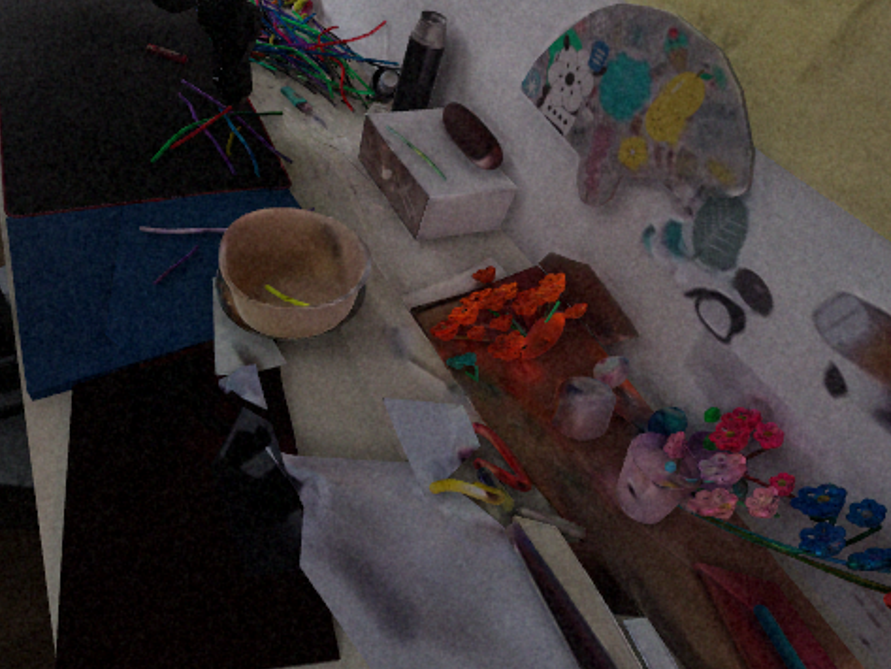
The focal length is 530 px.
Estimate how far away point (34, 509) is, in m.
1.01
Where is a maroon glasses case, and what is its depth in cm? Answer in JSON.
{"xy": [471, 140], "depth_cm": 83.2}
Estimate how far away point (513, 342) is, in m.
0.66
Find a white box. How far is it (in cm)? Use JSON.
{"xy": [436, 210], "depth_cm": 79.9}
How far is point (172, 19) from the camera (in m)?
1.14
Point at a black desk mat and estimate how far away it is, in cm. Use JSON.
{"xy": [76, 155], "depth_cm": 80.6}
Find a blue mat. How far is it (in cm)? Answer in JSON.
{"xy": [61, 287], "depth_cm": 64.5}
